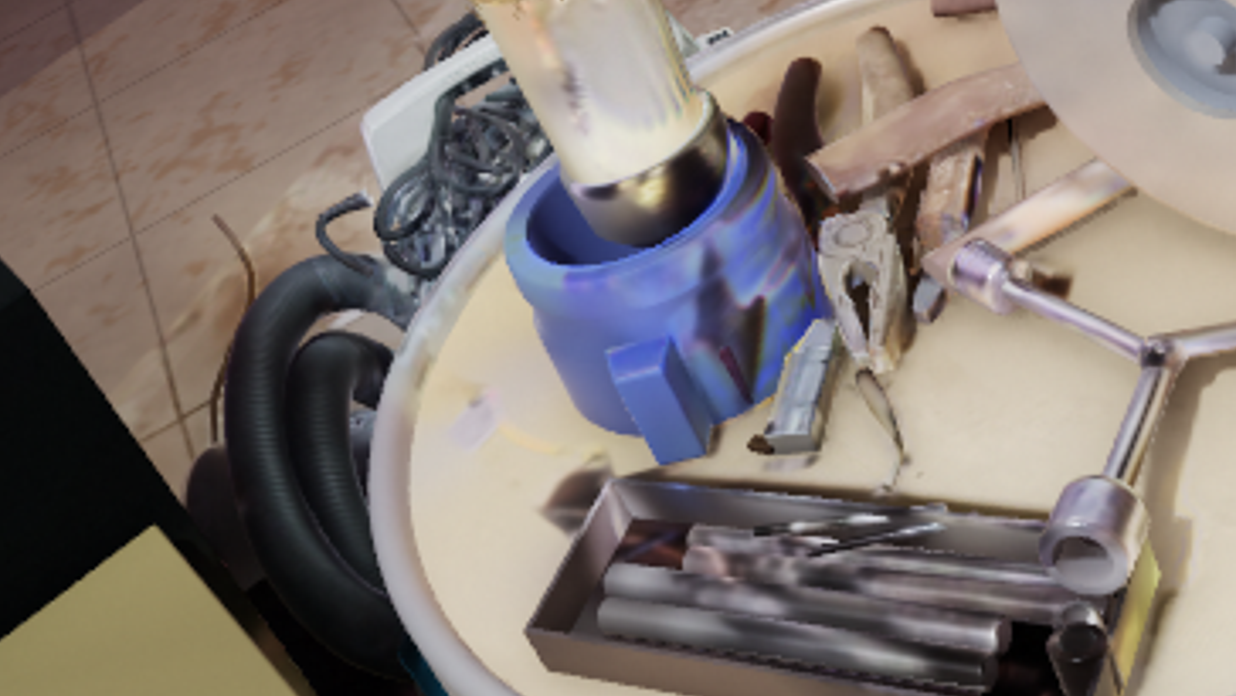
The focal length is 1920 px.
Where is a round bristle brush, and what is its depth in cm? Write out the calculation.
Position in the image: (572, 42)
Edge pixels: (534, 115), (675, 41)
Span in pixels = sqrt((675 - 534)**2 + (115 - 41)**2) = 159 px
Actual span ~ 4.8 cm
Distance from the camera = focal length * actual span / span in pixels = 1920 * 4.8 / 159 = 58.0 cm
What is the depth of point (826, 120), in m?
0.72
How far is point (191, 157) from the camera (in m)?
2.30
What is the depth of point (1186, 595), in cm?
48.2
